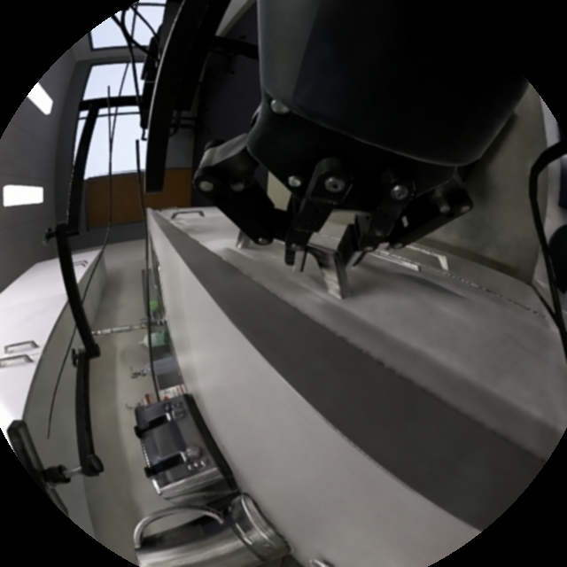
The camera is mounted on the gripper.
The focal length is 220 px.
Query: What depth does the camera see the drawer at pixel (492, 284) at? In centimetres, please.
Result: around 32.0 centimeters
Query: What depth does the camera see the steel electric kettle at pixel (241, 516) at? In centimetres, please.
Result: around 20.8 centimeters
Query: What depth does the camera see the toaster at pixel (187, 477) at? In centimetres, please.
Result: around 29.1 centimeters
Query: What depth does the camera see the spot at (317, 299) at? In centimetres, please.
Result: around 14.4 centimeters
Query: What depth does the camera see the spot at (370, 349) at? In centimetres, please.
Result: around 9.5 centimeters
